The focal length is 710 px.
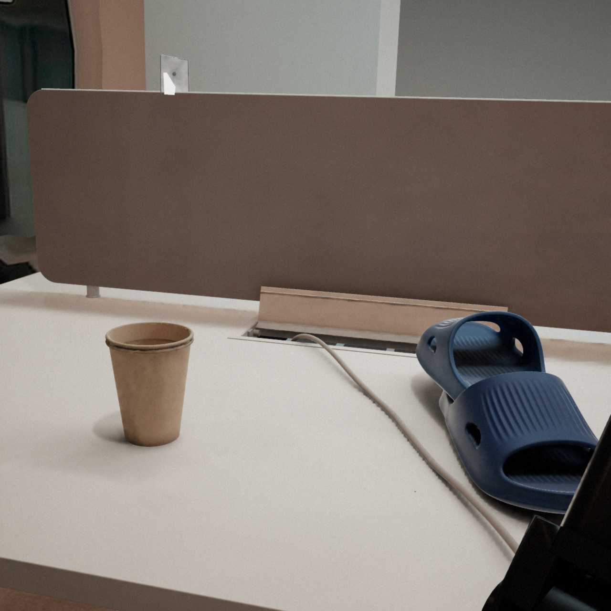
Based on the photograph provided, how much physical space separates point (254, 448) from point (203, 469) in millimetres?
62

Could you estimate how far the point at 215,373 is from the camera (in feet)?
2.89

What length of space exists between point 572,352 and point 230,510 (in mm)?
626

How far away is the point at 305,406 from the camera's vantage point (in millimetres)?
785

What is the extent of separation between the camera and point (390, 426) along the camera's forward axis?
740 mm

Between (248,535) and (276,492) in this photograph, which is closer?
(248,535)

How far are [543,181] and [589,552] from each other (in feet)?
2.75

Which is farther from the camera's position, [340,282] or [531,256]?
[340,282]

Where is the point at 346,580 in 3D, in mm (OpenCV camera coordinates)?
(28, 187, 487)

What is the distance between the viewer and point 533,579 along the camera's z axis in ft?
0.84

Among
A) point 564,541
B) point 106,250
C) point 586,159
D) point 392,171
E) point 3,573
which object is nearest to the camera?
point 564,541

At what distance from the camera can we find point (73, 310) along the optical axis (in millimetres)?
1147

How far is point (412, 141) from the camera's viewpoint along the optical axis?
1.04 meters

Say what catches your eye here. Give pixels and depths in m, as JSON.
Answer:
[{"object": "paper cup", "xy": [140, 382], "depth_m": 0.650}, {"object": "blue slipper", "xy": [544, 402], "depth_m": 0.630}, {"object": "cable hatch lid", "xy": [334, 308], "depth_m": 1.088}]

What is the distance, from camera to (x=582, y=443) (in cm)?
59.1

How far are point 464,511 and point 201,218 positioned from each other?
708 millimetres

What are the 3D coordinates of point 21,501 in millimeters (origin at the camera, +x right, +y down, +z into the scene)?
(-228, 157, 573)

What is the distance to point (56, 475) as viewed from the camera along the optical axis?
617 mm
